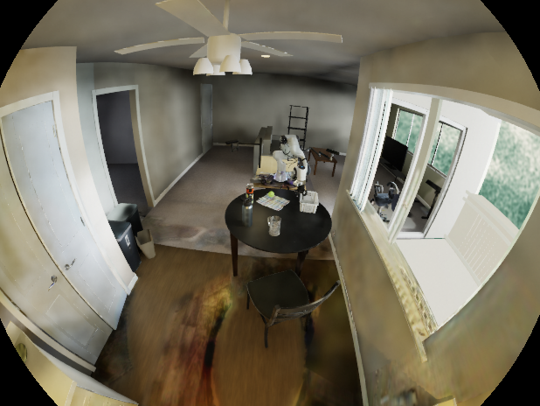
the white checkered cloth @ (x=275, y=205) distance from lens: 2.10 m
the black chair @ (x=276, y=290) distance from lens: 1.53 m
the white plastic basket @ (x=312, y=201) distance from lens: 2.22 m
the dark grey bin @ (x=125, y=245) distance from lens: 1.78 m
